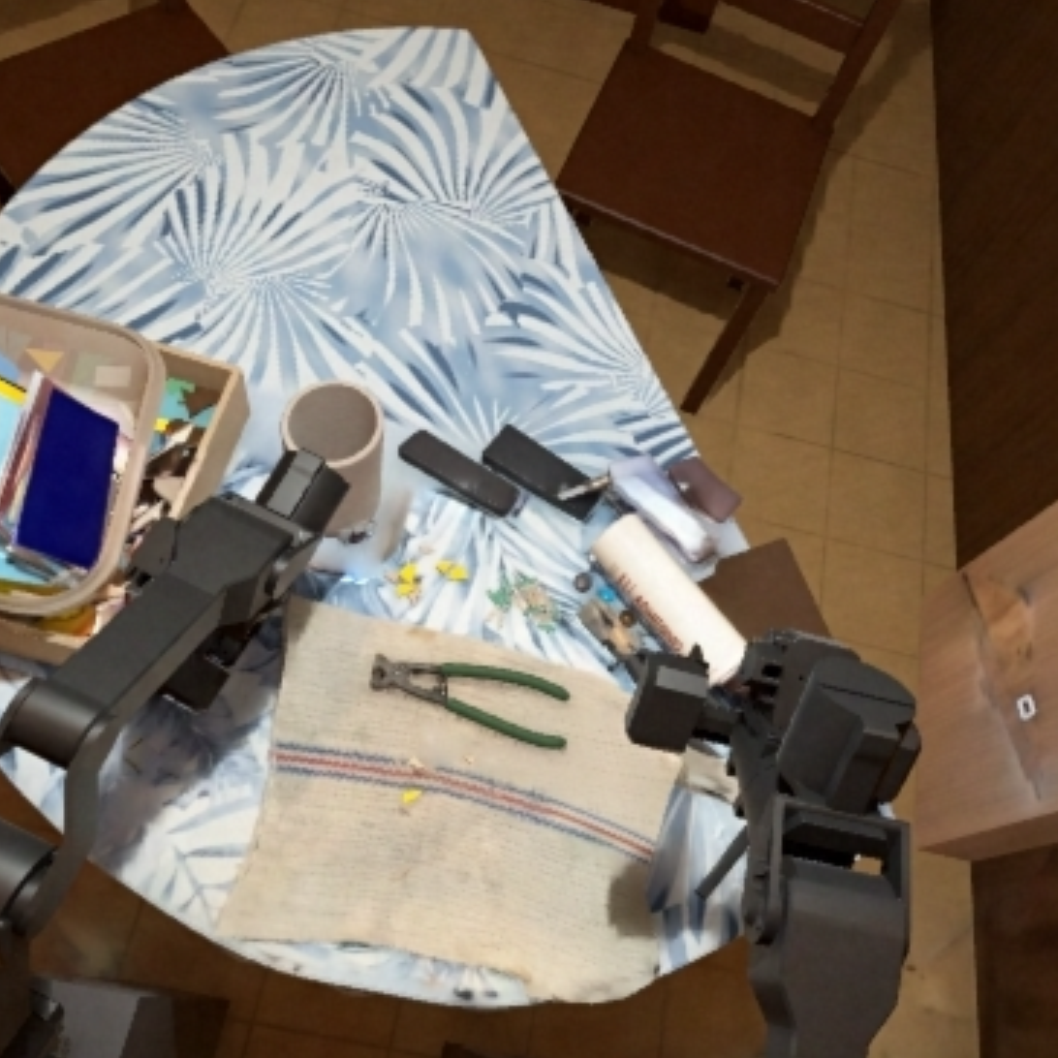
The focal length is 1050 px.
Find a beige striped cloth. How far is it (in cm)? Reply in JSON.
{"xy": [326, 867], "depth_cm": 91.4}
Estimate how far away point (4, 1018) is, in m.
0.64
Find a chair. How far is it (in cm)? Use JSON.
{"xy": [91, 77], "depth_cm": 160.4}
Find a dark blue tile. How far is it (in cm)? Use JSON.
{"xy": [50, 498], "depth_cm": 81.2}
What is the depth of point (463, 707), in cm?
97.5
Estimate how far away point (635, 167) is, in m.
1.74
